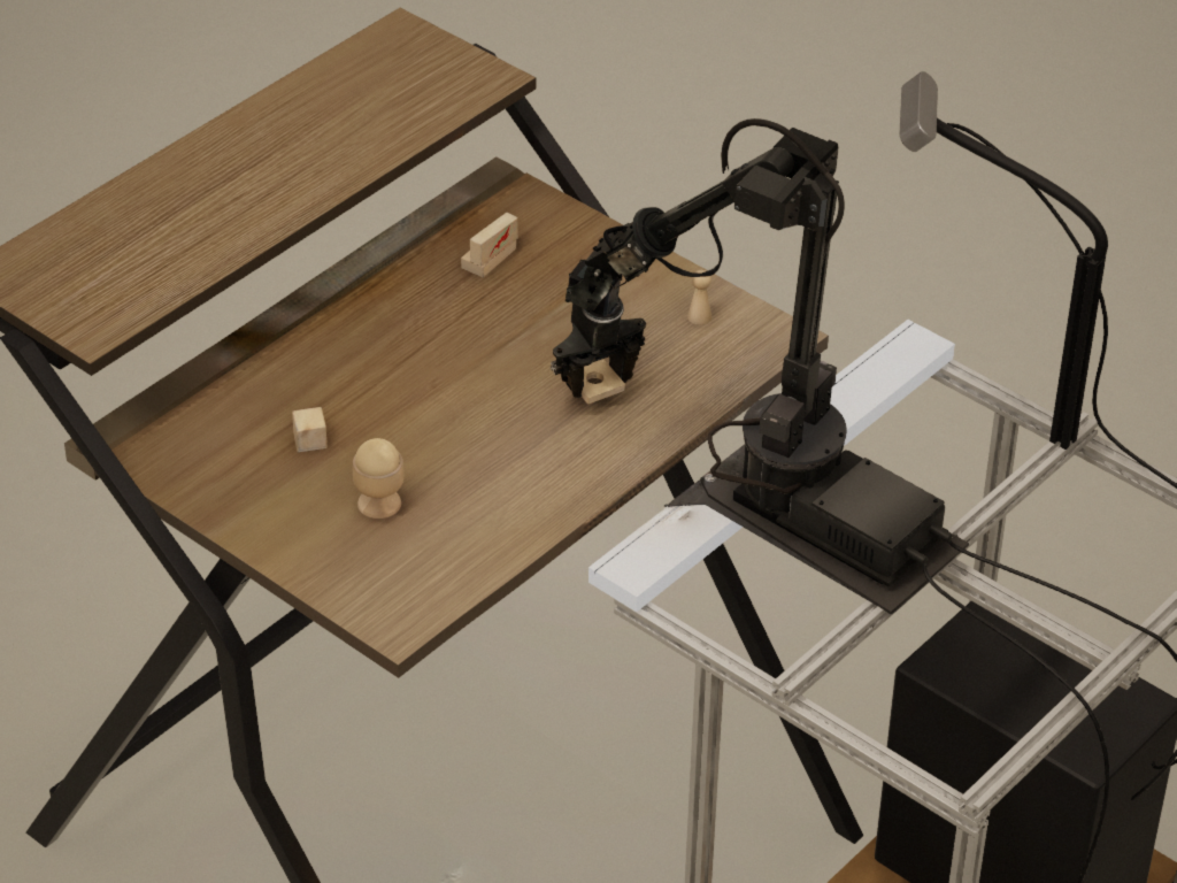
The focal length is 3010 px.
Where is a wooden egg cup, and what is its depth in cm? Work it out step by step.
Position in the image: (375, 501)
Endpoints: (355, 485), (401, 485)
Size in the image = 401 - 355 = 46 px
True size ≈ 4.3 cm
Depth = focal length × true size / size in the image = 3010 × 4.3 / 46 = 281.4 cm
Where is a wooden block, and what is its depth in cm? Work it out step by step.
Position in the image: (486, 250)
Endpoints: (470, 256), (517, 221)
Size in the image = √((517 - 470)² + (256 - 221)²) = 59 px
True size ≈ 6.4 cm
Depth = focal length × true size / size in the image = 3010 × 6.4 / 59 = 326.5 cm
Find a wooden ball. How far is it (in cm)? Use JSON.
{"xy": [375, 454], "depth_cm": 283.2}
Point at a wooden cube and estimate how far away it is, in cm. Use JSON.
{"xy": [305, 432], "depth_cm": 292.9}
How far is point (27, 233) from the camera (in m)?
2.98
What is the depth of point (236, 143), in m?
3.10
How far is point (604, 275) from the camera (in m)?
2.86
